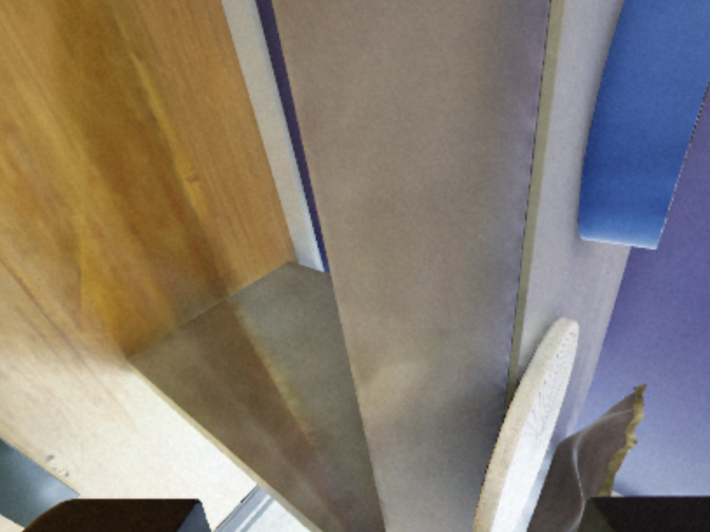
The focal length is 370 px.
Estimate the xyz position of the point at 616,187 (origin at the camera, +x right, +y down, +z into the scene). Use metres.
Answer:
(0.081, -0.024, 0.114)

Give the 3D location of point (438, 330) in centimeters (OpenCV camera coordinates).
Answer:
(3.1, 2.4, 13.5)

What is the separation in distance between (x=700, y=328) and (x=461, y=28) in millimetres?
630

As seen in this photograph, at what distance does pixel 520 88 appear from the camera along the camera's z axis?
83 millimetres

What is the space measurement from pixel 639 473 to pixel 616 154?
0.86 m

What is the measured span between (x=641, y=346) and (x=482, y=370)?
1.959 ft

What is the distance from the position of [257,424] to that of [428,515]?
0.42 meters

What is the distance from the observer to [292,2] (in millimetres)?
113

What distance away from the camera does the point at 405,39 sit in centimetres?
9.6

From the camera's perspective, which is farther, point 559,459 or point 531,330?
point 559,459

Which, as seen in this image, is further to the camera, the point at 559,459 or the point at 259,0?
the point at 259,0

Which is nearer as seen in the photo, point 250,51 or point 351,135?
point 351,135

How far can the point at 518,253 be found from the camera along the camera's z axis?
0.10 m

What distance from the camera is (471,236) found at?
108mm

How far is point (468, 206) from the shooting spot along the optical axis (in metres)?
0.10

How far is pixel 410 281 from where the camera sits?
5.23 inches

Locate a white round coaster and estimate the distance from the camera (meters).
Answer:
[499,484], 0.110 meters

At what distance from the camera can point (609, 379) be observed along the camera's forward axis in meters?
0.62
